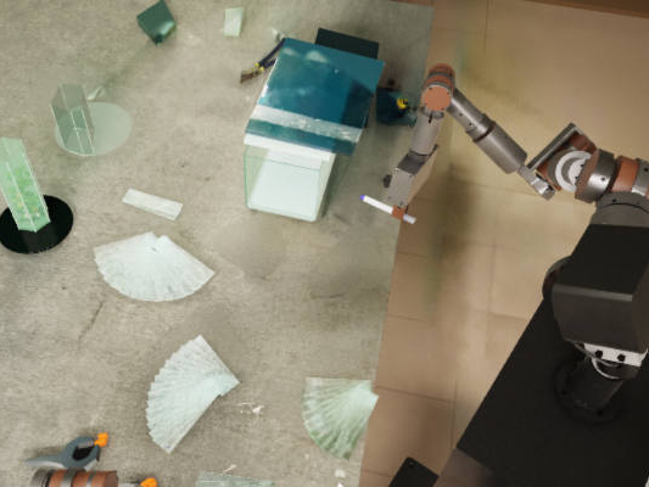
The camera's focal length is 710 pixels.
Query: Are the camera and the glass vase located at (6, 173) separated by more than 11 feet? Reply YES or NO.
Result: NO.
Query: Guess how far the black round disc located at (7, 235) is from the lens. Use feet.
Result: 5.3 feet.
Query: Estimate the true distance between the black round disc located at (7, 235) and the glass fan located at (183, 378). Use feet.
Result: 1.9 feet.
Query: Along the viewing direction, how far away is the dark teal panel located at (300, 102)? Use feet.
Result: 5.5 feet.
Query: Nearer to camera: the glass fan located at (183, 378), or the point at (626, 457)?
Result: The point at (626, 457).
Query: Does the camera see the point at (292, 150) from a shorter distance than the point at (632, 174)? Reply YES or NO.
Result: NO.
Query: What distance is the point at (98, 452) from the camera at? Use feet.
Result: 4.3 feet.
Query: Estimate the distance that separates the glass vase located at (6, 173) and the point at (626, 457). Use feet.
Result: 4.2 feet.
